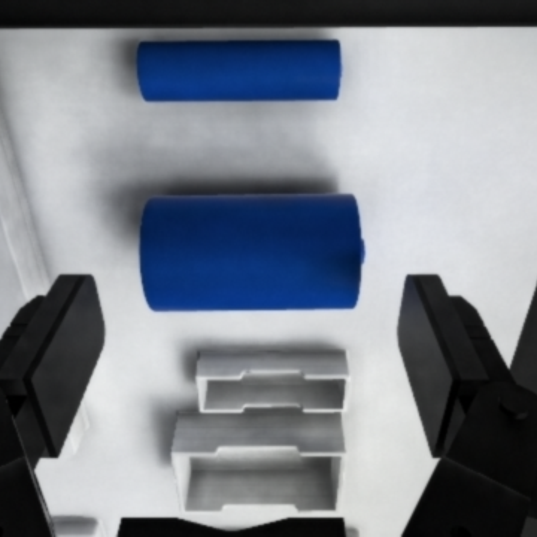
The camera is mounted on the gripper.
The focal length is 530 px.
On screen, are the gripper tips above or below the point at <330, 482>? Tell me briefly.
In the photo, the gripper tips are above the point at <330, 482>.
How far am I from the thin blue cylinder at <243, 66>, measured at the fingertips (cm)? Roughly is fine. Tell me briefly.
6 cm from the fingertips.
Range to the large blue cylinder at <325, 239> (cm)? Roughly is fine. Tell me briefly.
It's about 14 cm away.
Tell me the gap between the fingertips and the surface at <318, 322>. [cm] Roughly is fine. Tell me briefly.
The fingertips are 6 cm from the surface at <318, 322>.
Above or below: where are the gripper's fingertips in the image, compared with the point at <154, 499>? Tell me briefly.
In the image, the gripper's fingertips are above the point at <154, 499>.
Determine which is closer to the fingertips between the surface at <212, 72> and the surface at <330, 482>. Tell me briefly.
Closest is the surface at <212, 72>.
